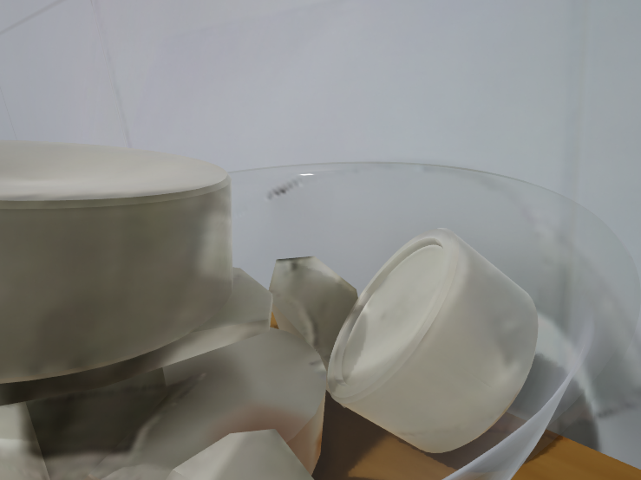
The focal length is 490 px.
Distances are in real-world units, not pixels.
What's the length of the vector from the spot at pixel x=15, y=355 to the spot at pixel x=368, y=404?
approx. 7.3 centimeters
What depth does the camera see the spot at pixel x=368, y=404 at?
approx. 11.4 centimeters
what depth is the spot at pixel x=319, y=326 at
approx. 16.3 centimeters
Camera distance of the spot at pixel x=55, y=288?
approx. 7.5 centimeters
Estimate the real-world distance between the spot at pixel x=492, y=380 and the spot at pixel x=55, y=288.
approx. 8.9 centimeters
